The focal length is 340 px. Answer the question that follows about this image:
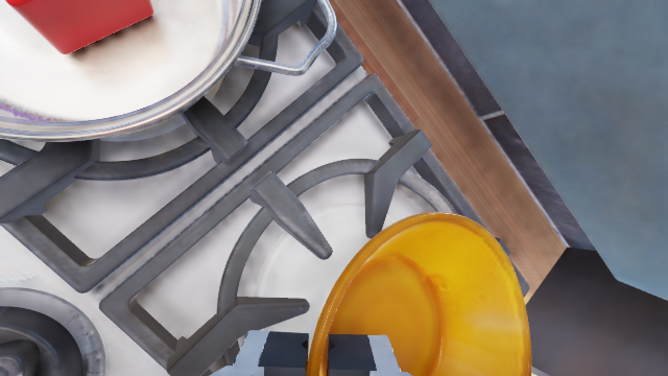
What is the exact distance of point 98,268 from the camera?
0.363ft

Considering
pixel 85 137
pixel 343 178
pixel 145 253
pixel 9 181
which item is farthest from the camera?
pixel 343 178

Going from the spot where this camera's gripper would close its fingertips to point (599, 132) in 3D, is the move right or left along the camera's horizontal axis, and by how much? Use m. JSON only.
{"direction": "right", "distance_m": 0.088}

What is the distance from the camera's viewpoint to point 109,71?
0.104 metres

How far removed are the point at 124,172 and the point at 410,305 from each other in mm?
105

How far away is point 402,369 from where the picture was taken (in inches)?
4.43

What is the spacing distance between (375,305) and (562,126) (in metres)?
0.090

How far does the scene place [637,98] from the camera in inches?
3.55

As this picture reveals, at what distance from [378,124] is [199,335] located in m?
0.112

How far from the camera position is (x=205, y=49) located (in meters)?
0.113

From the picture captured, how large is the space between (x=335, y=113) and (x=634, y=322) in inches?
6.52

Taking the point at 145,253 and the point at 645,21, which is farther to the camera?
the point at 145,253

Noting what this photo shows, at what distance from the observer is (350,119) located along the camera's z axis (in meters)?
0.153

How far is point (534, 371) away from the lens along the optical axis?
0.173 meters

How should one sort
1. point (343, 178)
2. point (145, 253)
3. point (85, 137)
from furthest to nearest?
1. point (343, 178)
2. point (145, 253)
3. point (85, 137)

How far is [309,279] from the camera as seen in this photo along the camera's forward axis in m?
0.138

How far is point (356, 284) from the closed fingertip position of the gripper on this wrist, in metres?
0.026

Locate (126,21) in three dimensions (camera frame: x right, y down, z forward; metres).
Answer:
(-0.062, -0.050, 0.101)

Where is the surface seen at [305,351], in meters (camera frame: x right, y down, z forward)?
(-0.006, 0.035, 0.073)

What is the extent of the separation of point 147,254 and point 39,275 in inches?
1.29

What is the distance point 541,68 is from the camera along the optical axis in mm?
108

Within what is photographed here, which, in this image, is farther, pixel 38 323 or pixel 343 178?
pixel 343 178

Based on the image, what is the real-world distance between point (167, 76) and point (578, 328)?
0.215m

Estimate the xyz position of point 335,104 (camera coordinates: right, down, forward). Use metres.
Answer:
(0.001, -0.034, 0.140)

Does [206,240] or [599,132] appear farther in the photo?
[206,240]

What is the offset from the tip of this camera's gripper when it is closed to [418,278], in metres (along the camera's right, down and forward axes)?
(0.034, -0.012, 0.032)
